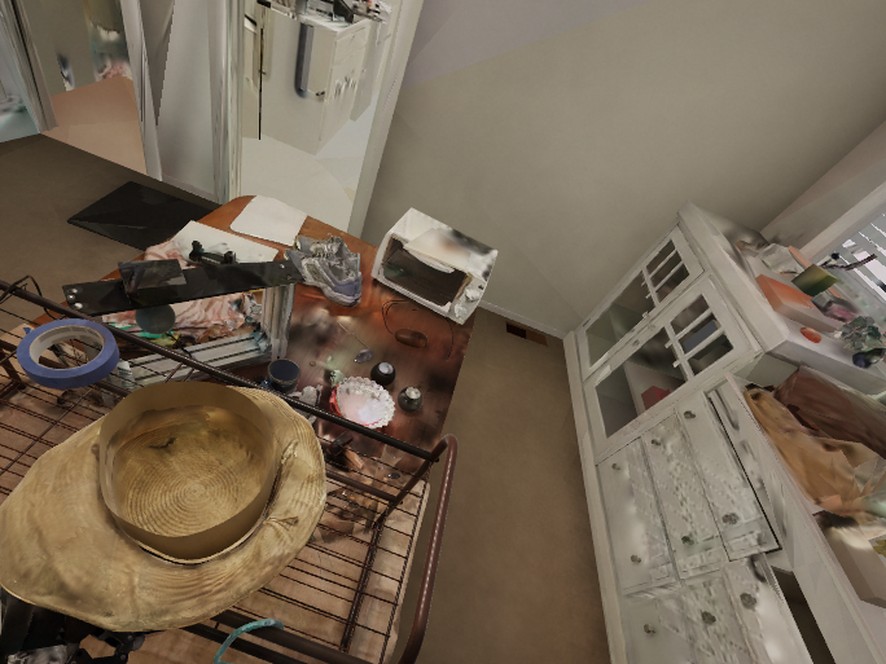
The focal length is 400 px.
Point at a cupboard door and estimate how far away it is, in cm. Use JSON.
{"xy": [698, 376], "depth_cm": 167.7}
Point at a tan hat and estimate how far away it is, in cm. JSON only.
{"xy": [157, 527], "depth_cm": 45.3}
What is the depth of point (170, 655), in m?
0.625
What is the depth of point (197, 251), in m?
1.184
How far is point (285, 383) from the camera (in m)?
0.915
